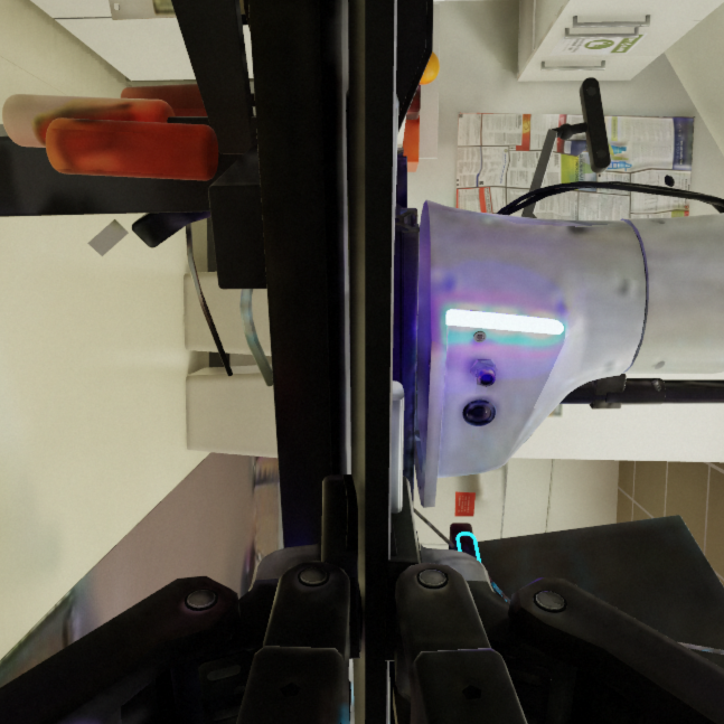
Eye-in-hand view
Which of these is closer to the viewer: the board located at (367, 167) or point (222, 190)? the board located at (367, 167)
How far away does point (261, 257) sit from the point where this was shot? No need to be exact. 29 cm
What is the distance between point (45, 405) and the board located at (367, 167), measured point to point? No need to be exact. 166 cm
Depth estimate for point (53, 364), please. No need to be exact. 162 cm
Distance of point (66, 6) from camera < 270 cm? yes
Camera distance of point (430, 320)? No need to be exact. 43 cm
